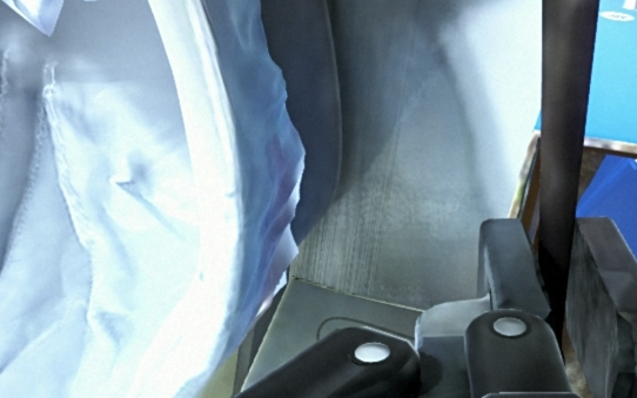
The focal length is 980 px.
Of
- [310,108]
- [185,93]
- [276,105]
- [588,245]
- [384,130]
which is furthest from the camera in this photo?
[384,130]

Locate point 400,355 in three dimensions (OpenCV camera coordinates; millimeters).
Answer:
(10, 19, 120)

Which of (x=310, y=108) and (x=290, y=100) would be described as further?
(x=310, y=108)

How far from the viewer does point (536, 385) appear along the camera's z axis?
11.0 cm

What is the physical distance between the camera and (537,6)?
1.663 feet

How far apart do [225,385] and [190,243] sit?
179 mm

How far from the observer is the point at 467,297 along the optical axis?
0.587 meters

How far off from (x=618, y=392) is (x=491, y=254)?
0.033m

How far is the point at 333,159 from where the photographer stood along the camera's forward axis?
54.0 cm

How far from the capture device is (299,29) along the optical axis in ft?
1.474

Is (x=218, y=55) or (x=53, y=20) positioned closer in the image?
(x=218, y=55)

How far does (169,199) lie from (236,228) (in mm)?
220

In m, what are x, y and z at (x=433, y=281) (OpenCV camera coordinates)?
(0.070, 0.050, 0.590)

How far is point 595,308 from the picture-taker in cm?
14.8

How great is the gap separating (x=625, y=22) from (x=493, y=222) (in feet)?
0.984

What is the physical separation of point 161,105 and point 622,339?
0.434 metres

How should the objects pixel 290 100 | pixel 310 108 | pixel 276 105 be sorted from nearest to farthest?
pixel 276 105
pixel 290 100
pixel 310 108

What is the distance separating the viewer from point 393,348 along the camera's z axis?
121 mm

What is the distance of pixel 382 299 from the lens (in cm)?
60.7

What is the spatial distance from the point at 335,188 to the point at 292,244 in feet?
0.464

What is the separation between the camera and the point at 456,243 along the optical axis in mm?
575

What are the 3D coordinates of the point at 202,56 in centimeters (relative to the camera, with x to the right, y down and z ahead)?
(-3.3, -4.1, 28.6)

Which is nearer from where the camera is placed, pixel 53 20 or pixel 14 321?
pixel 53 20
